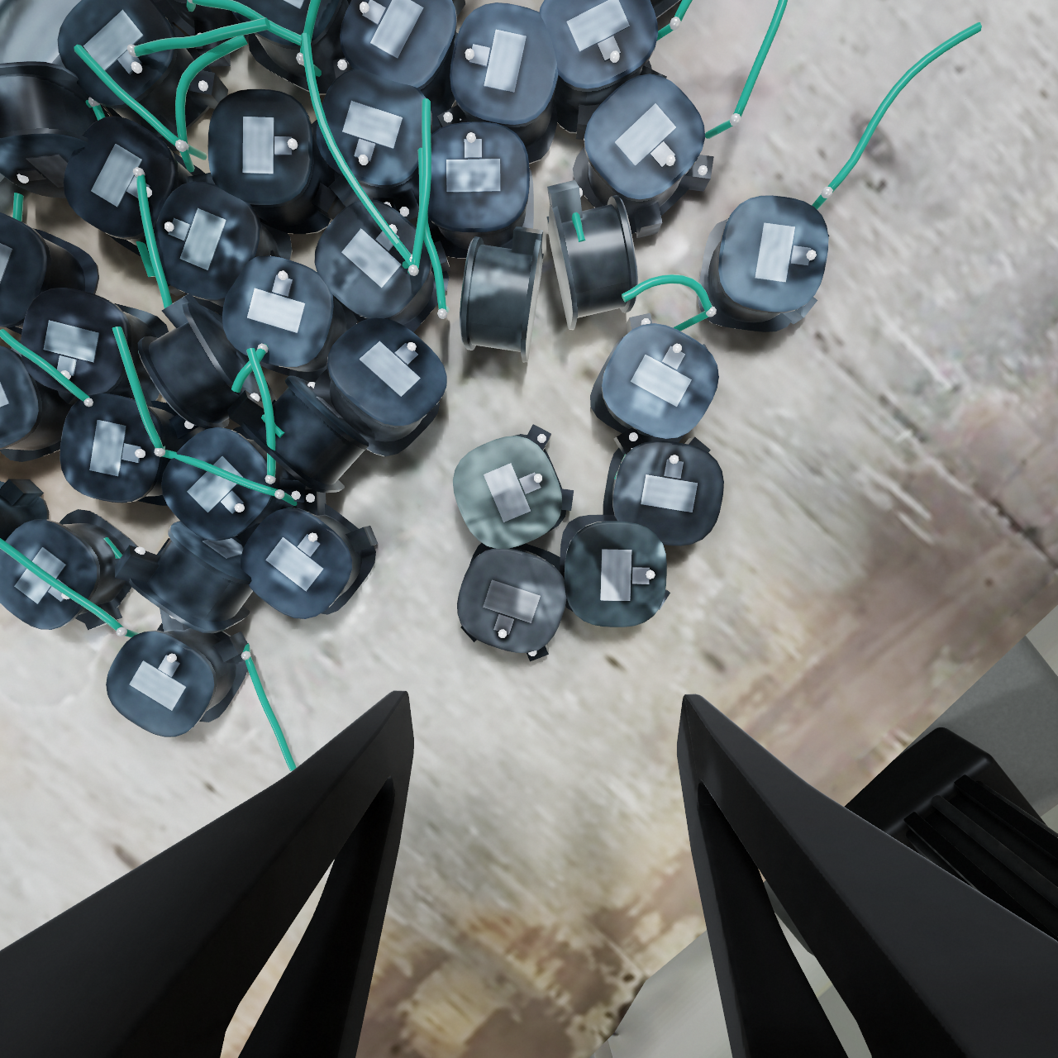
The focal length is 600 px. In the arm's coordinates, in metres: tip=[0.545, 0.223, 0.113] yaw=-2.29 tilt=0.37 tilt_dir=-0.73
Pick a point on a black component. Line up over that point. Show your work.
Black component: pixel (634, 488)
Spot straight below the gripper: (544, 618)
Error right in the picture ≈ 0.028 m
Error up in the picture ≈ 0.042 m
Picture right, in the arm's axes = (cos(yaw), sin(yaw)) = (cos(-2.29), sin(-2.29)) = (-0.659, -0.752)
Picture up, in the arm's axes = (-sin(yaw), cos(yaw)) = (0.752, -0.659)
Move = error right × picture right + error up × picture up = 0.028 × (-0.659, -0.752) + 0.042 × (0.752, -0.659) = (0.013, -0.049) m
Target = tip + move = (0.545, 0.223) + (0.013, -0.049) = (0.558, 0.174) m
Distance to move = √(0.013² + (-0.049)²) = 0.051 m
Lined up to begin with (within 0.02 m)? 0.051 ≥ 0.02, so no
